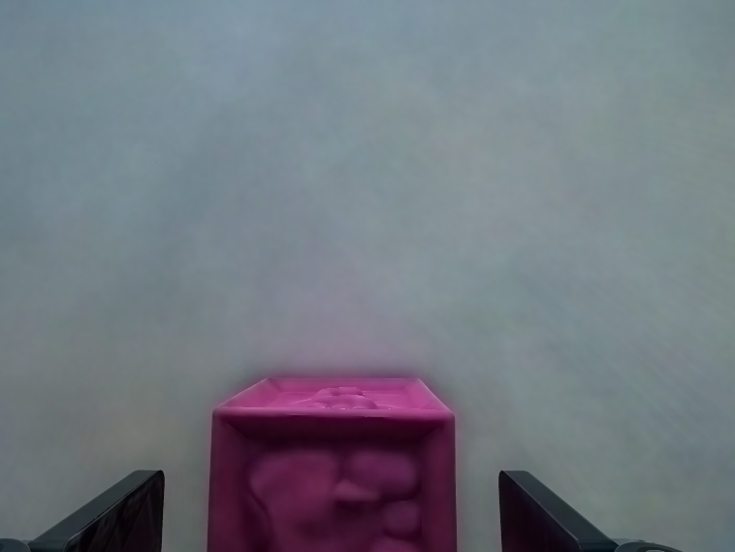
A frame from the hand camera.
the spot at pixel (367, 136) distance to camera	161 mm
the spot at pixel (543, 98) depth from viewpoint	166 mm
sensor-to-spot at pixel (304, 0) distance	166 mm
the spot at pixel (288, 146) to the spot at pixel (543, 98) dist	96 mm
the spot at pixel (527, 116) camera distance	165 mm
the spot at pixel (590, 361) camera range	156 mm
